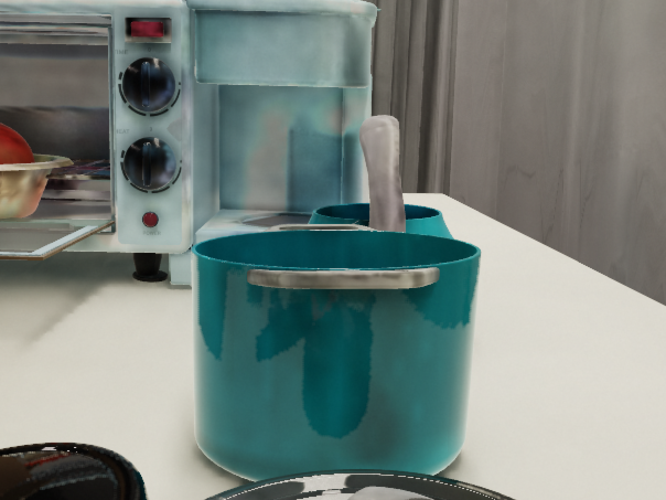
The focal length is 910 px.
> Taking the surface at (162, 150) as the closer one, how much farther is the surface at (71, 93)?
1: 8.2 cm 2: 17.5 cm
2: 17.5 cm
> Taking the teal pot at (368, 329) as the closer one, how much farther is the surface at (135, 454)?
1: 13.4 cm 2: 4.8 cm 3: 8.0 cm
2: 4.8 cm
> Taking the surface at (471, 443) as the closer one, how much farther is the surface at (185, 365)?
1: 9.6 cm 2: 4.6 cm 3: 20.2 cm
1: 9.6 cm
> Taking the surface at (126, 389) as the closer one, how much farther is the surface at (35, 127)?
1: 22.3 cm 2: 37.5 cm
2: 37.5 cm
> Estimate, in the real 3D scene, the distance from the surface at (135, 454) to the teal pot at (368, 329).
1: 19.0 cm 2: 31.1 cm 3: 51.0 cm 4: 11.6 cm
4: 11.6 cm
